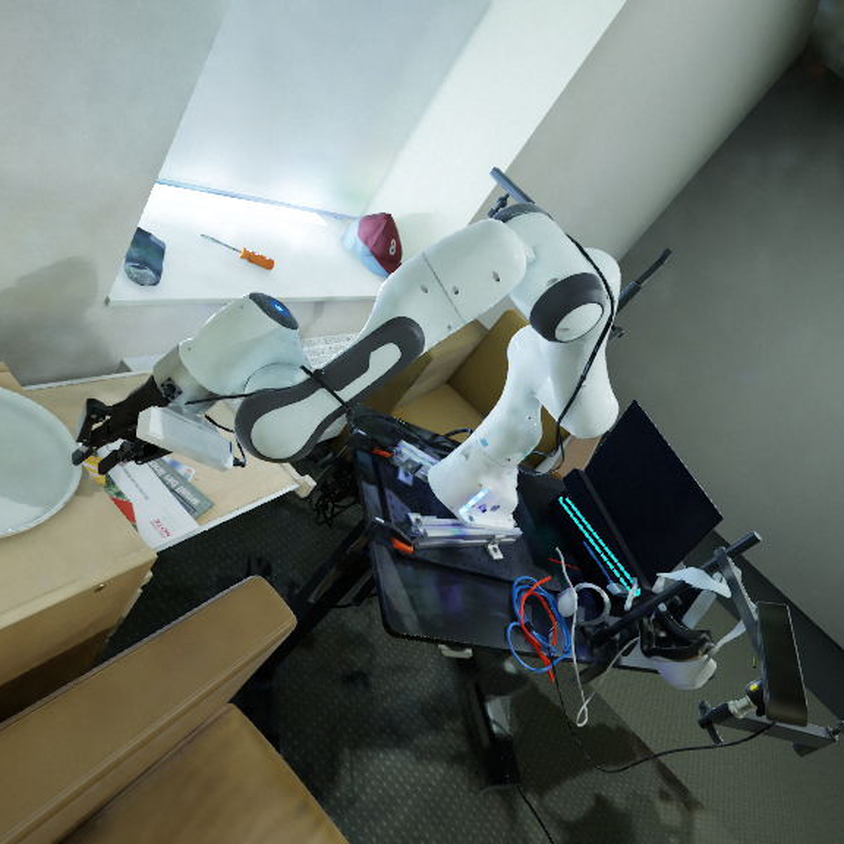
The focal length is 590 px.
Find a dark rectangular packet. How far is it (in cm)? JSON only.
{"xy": [194, 504], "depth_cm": 94.8}
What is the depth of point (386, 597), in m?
1.007
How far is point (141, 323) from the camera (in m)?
1.191
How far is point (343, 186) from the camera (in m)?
1.994
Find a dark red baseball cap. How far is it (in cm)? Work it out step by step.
Position in the image: (371, 229)
Edges: (366, 215), (401, 260)
Size in pixels = √((401 − 366)² + (260 − 215)²) = 57 px
Physical size ≈ 18.7 cm
Distance from the camera = focal length × physical size / size in pixels = 590 × 18.7 / 57 = 193.6 cm
